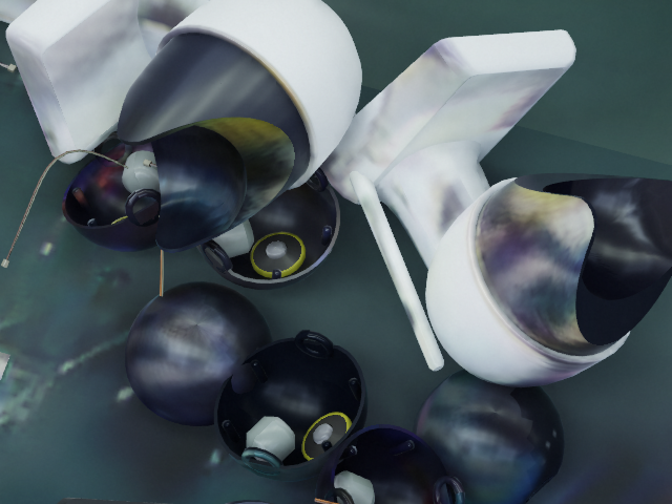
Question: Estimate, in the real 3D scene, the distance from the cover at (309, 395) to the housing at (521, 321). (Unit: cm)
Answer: 15 centimetres

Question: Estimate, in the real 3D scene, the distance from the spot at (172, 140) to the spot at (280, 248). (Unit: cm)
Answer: 11 centimetres

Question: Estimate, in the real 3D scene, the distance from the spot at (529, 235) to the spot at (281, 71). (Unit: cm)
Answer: 16 centimetres

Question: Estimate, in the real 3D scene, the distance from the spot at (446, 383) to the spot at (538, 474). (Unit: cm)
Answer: 7 centimetres

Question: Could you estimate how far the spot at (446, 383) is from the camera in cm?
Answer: 112 centimetres

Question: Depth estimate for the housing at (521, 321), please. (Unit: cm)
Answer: 105 centimetres

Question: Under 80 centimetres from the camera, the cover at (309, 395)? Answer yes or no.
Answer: no

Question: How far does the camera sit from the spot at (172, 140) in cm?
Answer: 111 centimetres

